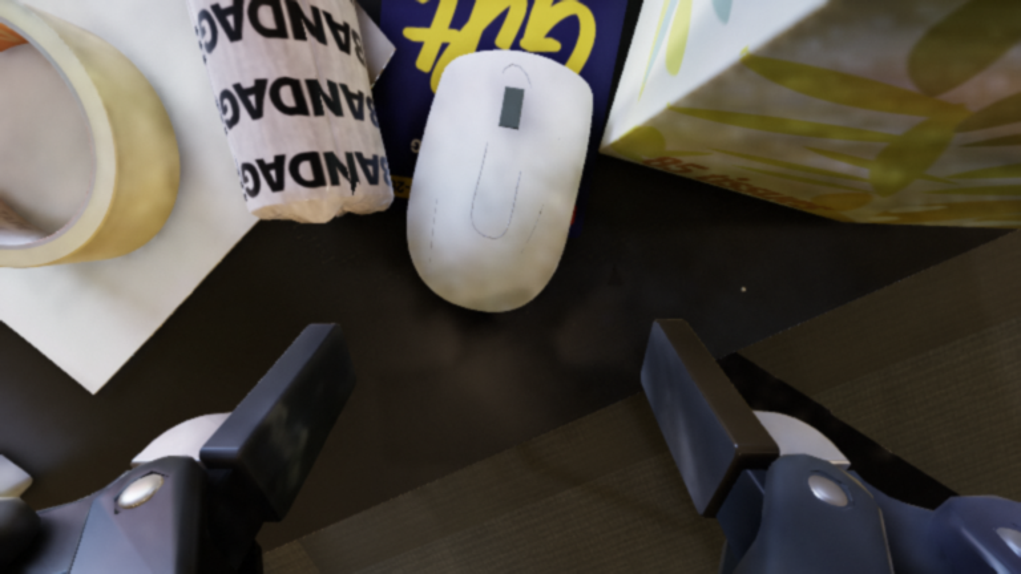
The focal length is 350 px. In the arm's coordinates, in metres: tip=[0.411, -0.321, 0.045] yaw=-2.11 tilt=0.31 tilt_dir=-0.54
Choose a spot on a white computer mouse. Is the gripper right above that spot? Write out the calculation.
White computer mouse: pixel (492, 125)
Where the gripper would land: (501, 300)
Offset right in the image ~ -0.002 m
Offset up in the image ~ 0.060 m
Image right, in the arm's axes = (cos(yaw), sin(yaw)) = (cos(-2.11), sin(-2.11)) = (-0.513, -0.858)
Image up, in the arm's axes = (-sin(yaw), cos(yaw)) = (0.858, -0.513)
Move = offset right * image right + offset up * image up = -0.002 * (-0.513, -0.858) + 0.060 * (0.858, -0.513) = (0.053, -0.029) m
Target = tip + move = (0.411, -0.321) + (0.053, -0.029) = (0.464, -0.350) m
Distance to move = sqrt(0.053**2 + (-0.029)**2) = 0.060 m
Lined up (within 0.02 m)? 0.060 >= 0.02, so no
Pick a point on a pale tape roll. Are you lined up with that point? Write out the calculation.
Pale tape roll: pixel (148, 148)
Where the gripper would land: (501, 300)
Offset right in the image ~ -0.133 m
Offset up in the image ~ 0.056 m
Image right, in the arm's axes = (cos(yaw), sin(yaw)) = (cos(-2.11), sin(-2.11)) = (-0.513, -0.858)
Image up, in the arm's axes = (-sin(yaw), cos(yaw)) = (0.858, -0.513)
Move = offset right * image right + offset up * image up = -0.133 * (-0.513, -0.858) + 0.056 * (0.858, -0.513) = (0.116, 0.085) m
Target = tip + move = (0.411, -0.321) + (0.116, 0.085) = (0.527, -0.236) m
Distance to move = sqrt(0.116**2 + 0.085**2) = 0.144 m
Lined up (within 0.02 m)? 0.144 >= 0.02, so no
